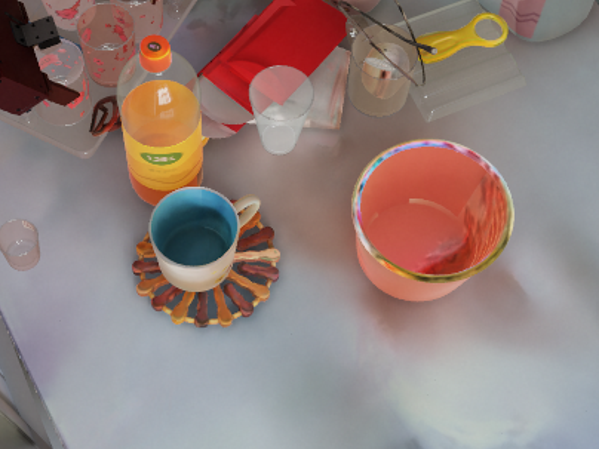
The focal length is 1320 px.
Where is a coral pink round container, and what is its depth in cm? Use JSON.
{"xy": [458, 203], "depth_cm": 152.9}
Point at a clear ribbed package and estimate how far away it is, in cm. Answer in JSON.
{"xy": [445, 79], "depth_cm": 161.8}
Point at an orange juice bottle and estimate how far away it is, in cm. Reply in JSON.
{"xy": [175, 153], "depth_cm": 141.5}
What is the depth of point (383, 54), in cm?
150.7
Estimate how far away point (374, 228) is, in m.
1.536
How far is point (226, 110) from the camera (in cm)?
155.1
